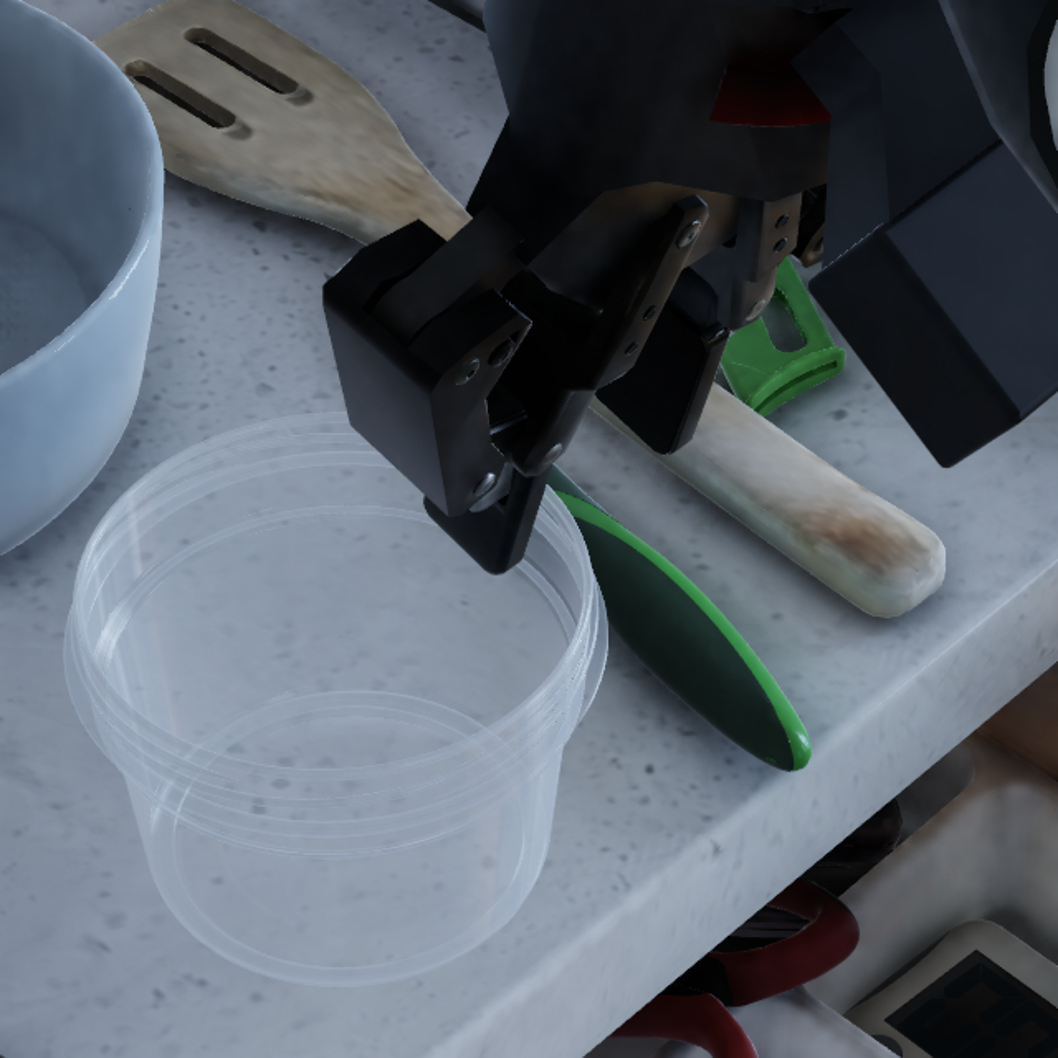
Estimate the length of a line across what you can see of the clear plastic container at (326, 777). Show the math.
Physical size ≈ 10.3 cm
Edge pixels: (67, 620), (558, 772)
Size in the image = √((558 − 67)² + (772 − 620)²) = 514 px
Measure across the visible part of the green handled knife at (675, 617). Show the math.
Physical size ≈ 2.1 cm
Edge pixels: (636, 657), (702, 591)
Size in the image = √((702 − 636)² + (657 − 591)²) = 93 px
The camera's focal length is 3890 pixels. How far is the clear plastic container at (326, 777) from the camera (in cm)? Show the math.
Depth = focal length × physical size / size in the image = 3890 × 10.3 / 514 = 78.0 cm
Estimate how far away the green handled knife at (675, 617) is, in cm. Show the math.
Depth = focal length × physical size / size in the image = 3890 × 2.1 / 93 = 87.8 cm
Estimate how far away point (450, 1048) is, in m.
0.796
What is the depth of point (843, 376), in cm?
94.5
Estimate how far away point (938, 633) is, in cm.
88.0
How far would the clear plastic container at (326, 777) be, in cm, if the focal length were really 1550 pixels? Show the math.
Depth = focal length × physical size / size in the image = 1550 × 10.3 / 514 = 31.1 cm
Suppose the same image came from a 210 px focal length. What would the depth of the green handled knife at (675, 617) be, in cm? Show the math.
Depth = focal length × physical size / size in the image = 210 × 2.1 / 93 = 4.7 cm
